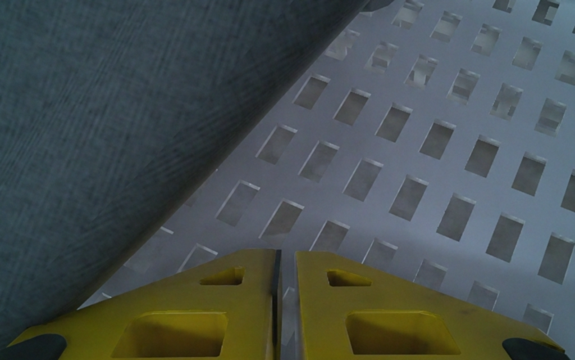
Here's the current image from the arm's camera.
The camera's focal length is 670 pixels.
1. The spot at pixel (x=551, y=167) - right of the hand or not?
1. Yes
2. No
1.
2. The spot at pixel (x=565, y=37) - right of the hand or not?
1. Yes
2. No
1.
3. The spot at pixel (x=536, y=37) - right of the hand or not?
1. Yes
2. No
1.
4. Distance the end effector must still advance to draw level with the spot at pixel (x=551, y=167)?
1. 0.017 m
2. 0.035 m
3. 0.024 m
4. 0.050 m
2.
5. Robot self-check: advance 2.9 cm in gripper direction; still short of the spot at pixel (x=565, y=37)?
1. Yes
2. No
1.
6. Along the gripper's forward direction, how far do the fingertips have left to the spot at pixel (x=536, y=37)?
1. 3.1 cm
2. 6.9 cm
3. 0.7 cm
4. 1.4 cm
2.
